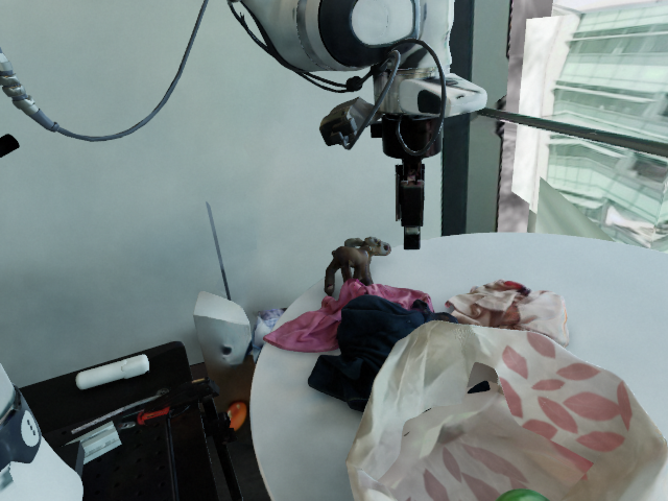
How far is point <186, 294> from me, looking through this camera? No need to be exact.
Roughly 73 in

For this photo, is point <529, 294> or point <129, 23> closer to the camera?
Point <529, 294>

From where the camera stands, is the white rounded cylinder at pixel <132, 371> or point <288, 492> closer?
Point <288, 492>

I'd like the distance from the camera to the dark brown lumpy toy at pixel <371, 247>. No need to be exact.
Roughly 42 in

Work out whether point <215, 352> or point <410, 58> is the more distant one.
Point <215, 352>

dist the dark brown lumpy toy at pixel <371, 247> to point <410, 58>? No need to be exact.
Roughly 24 in

